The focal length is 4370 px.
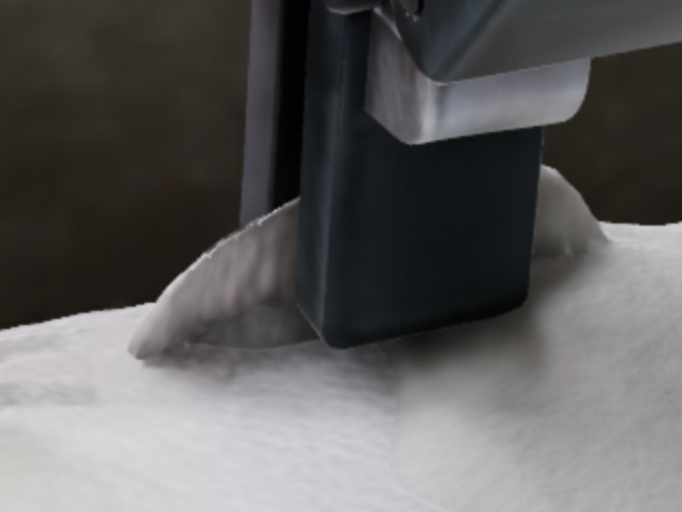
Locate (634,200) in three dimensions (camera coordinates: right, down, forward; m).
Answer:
(0.038, -0.007, 0.562)

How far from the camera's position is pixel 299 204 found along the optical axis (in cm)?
40.1

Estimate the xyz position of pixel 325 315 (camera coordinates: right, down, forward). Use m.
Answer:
(-0.001, 0.005, 0.401)

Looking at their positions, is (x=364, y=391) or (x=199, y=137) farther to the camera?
(x=199, y=137)

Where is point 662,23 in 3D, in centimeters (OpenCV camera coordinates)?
(2.7, -1.9, 36.0)

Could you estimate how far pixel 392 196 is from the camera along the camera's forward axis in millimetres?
396

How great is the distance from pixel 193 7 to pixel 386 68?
0.475ft

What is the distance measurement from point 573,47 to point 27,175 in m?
0.177

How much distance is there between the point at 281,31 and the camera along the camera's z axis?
0.397 m

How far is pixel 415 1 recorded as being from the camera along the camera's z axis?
359 millimetres

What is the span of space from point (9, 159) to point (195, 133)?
0.078 feet

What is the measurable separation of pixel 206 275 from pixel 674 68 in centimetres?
16.2

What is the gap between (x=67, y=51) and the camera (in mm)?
521

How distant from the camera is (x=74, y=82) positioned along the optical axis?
20.60 inches

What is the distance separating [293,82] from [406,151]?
0.014 metres

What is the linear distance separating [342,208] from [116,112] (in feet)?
0.448

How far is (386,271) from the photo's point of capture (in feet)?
1.314

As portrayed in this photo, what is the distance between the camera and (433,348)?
1.336ft

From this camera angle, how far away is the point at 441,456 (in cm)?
39.2

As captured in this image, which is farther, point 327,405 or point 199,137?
point 199,137
